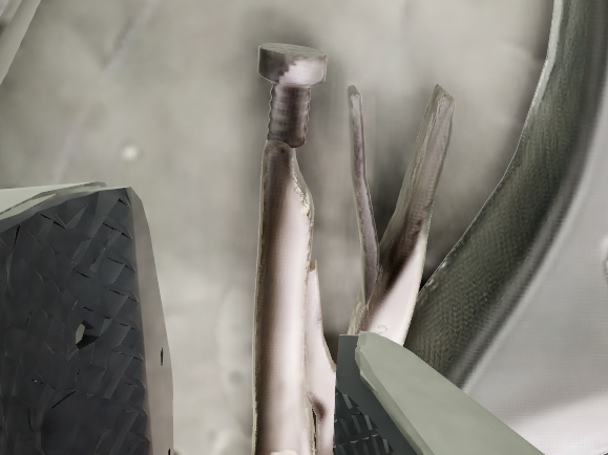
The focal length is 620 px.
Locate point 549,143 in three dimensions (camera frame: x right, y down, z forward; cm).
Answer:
(4.5, -1.5, 11.3)

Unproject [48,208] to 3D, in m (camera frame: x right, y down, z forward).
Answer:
(-0.019, -0.001, 0.046)

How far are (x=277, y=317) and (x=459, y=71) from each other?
6.2 centimetres

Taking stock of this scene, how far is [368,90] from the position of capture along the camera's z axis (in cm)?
12.2

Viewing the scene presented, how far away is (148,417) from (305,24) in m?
0.082

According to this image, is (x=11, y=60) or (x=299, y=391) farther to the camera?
(x=299, y=391)

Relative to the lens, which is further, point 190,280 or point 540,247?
point 190,280

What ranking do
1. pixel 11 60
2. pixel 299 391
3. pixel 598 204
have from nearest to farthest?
1. pixel 11 60
2. pixel 598 204
3. pixel 299 391

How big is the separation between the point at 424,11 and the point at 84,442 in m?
0.096

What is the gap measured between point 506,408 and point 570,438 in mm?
16

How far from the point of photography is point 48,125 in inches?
4.92

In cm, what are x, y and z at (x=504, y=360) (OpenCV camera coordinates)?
(3.9, 2.6, 12.2)

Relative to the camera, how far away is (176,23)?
11.7cm

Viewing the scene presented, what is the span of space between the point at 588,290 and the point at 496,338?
0.019m

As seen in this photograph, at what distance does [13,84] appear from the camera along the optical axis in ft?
0.398

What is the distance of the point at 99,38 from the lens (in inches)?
4.63

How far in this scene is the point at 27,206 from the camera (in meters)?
0.046

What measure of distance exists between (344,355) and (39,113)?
90 mm

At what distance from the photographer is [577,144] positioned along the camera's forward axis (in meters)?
0.108

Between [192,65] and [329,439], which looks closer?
[192,65]

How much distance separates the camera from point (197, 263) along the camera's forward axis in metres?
0.139

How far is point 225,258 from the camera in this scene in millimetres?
139

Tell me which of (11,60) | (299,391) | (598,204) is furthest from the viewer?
(299,391)
